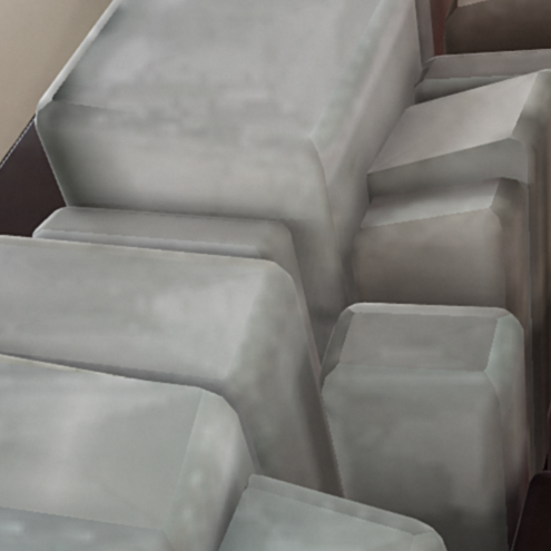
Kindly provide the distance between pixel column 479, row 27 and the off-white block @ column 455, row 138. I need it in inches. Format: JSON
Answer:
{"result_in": 1.5}
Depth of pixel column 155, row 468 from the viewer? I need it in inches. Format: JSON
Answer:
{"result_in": 5.7}
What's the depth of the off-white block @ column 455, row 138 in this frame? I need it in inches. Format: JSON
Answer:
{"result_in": 6.8}
